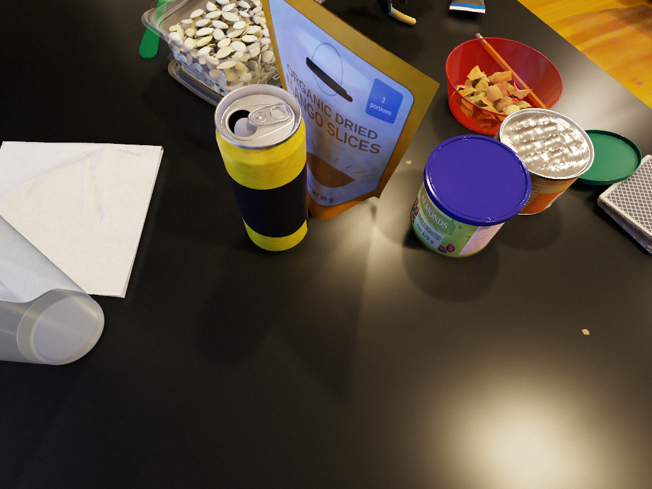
**The point at x=633, y=319 further away than the soda can @ x=271, y=208? Return a boolean.**
True

**ok so the point at x=13, y=93 and the point at x=624, y=264, which one is further away from the camera in this shot**
My answer is the point at x=13, y=93.

**Depth of the silver topped can @ x=549, y=190 from the viewer?**
Approximately 331 mm.

**Using depth, how far is the silver topped can @ x=549, y=190 from the soda can @ x=271, y=208?**
248 mm

**Estimate how far from the lens the point at x=81, y=474 is.**
Looks like 261 mm.

**What distance is the point at x=90, y=468 from the camera at?**
Roughly 263 mm from the viewpoint.

**Based on this photo, what's the distance between the point at x=624, y=264 and the point at x=442, y=179?**
Close to 203 mm.

